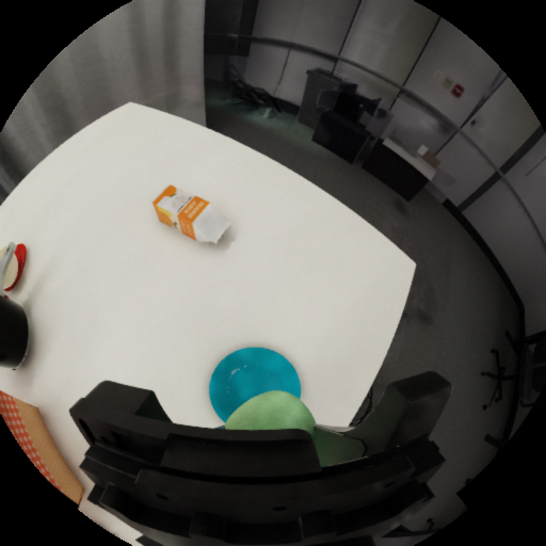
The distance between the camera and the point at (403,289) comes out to 11.8in.
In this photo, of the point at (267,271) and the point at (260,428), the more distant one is the point at (267,271).
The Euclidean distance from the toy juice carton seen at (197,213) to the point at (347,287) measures 8.5in.
